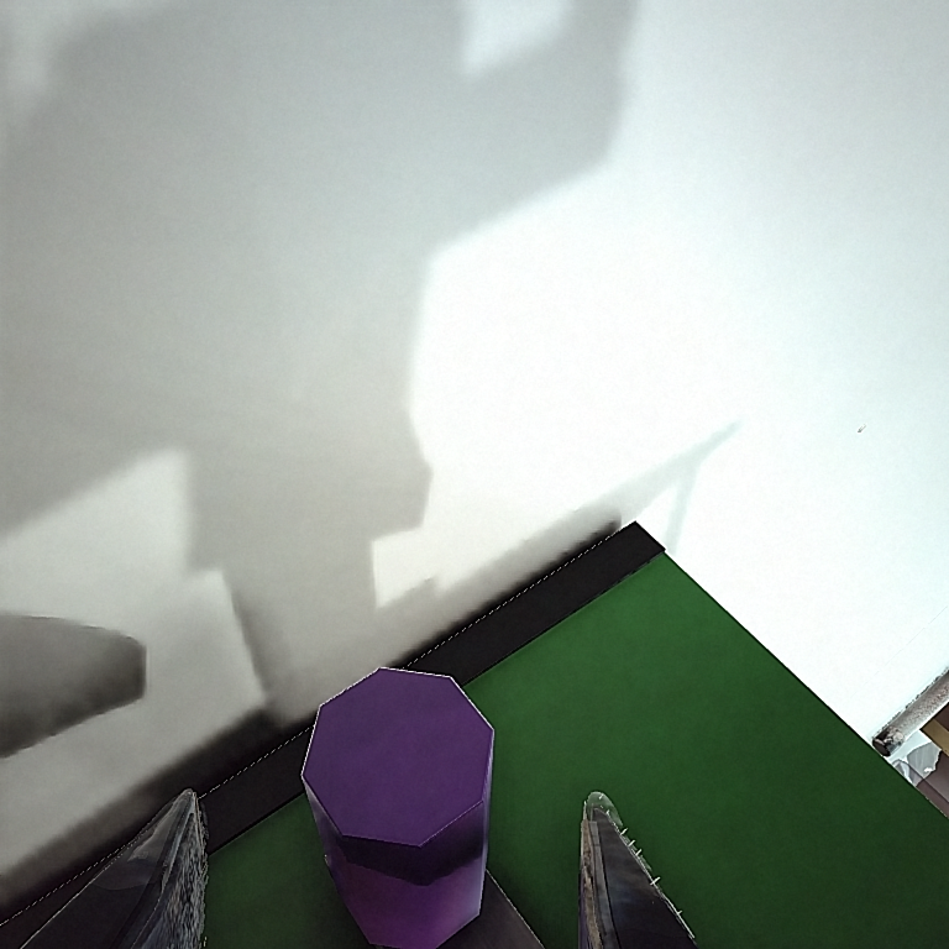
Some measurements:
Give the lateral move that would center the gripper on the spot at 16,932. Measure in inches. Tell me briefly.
2.0 inches to the left, roughly.
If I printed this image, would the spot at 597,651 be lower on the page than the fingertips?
No.
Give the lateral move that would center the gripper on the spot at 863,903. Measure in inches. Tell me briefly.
2.4 inches to the right, roughly.
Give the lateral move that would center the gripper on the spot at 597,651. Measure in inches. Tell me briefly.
1.1 inches to the right, roughly.
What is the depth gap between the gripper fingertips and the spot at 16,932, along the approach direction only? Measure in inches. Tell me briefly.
Something like 0.4 inches.
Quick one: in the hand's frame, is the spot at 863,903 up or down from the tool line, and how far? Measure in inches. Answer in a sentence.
Move 1.0 inches down.
